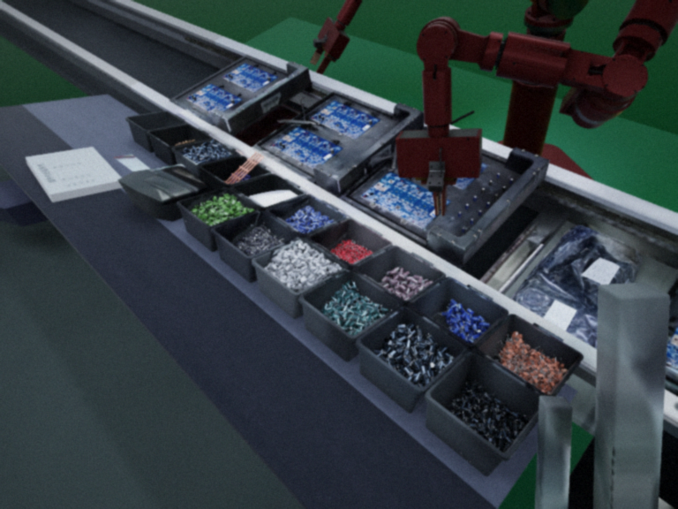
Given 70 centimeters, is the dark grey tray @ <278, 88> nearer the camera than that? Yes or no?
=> No
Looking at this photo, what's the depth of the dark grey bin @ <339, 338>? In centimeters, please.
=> The dark grey bin @ <339, 338> appears at a camera distance of 66.9 centimeters.
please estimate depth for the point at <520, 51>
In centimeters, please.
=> The distance from the camera to the point at <520, 51> is 69.0 centimeters.
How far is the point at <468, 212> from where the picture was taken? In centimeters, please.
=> The range from the camera to the point at <468, 212> is 90.9 centimeters.
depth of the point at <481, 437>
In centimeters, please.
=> In this image, the depth of the point at <481, 437> is roughly 53.1 centimeters.
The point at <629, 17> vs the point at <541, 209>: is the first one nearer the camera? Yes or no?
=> Yes
